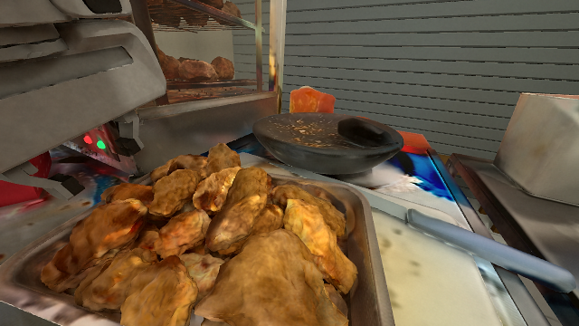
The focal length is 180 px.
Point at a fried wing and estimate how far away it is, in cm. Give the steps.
Position in the image: (166, 188)
Edges: (148, 210), (197, 172)
Apparent size = sqrt((197 - 148)**2 + (210 - 172)**2) = 62 px
Real size ~ 6.1 cm
Depth = focal length * real size / apparent size = 180 * 6.1 / 62 = 17.7 cm
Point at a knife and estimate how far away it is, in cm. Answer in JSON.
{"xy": [545, 269], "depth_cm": 18.7}
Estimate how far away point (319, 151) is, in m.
0.31
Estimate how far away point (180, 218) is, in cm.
17.6
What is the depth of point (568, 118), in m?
0.33
